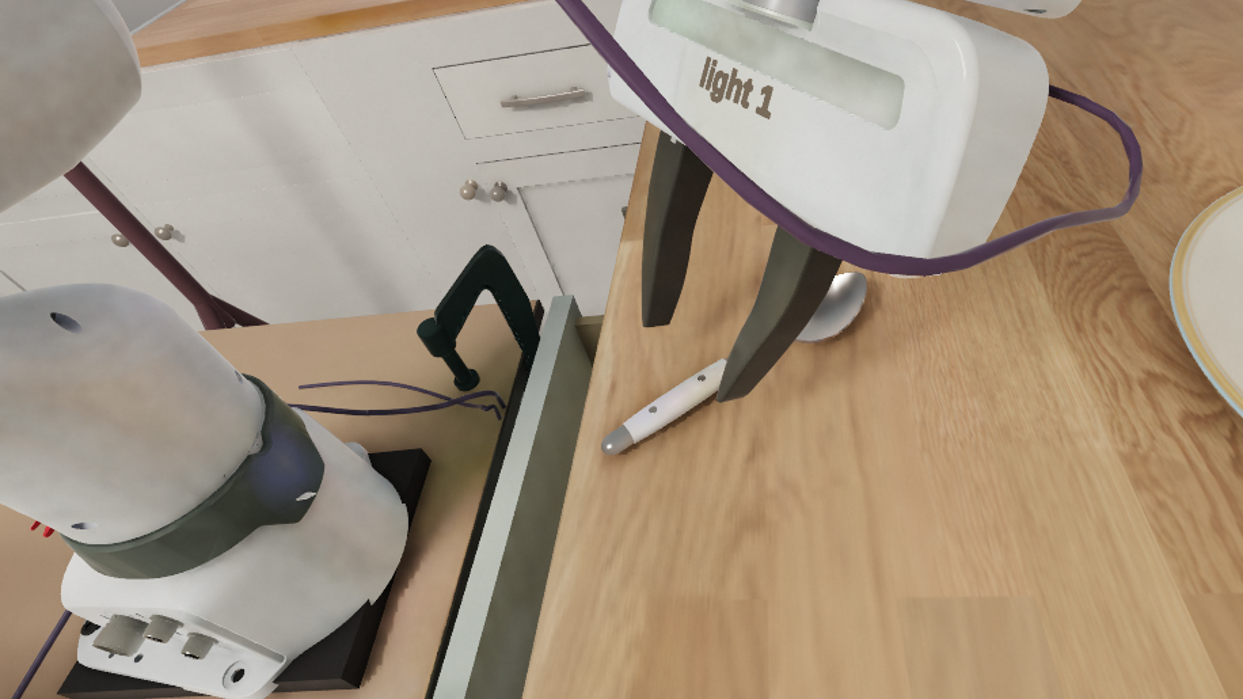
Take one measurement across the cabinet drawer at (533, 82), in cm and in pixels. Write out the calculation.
Real size ≈ 11.8 cm
Opposite edges: (529, 53), (540, 128)
Apparent size = √((540 − 529)² + (128 − 53)²) = 76 px
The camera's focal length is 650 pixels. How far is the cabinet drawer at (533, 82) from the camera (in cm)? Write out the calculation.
Depth = focal length × real size ÷ apparent size = 650 × 11.8 ÷ 76 = 100.9 cm
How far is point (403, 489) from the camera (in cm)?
48.9
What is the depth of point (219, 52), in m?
1.01
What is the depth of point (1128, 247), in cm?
36.1
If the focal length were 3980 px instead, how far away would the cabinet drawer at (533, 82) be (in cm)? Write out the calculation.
Depth = focal length × real size ÷ apparent size = 3980 × 11.8 ÷ 76 = 617.9 cm
